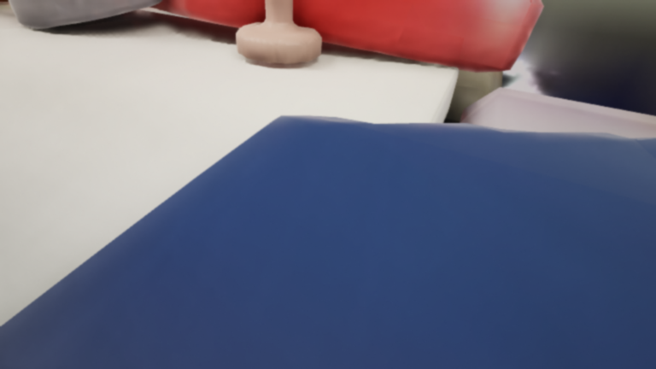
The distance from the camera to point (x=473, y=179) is 0.081 meters.
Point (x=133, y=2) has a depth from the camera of 0.235 meters.
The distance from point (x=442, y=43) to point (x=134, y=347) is 0.226 meters.
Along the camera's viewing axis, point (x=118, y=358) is 0.042 meters out.
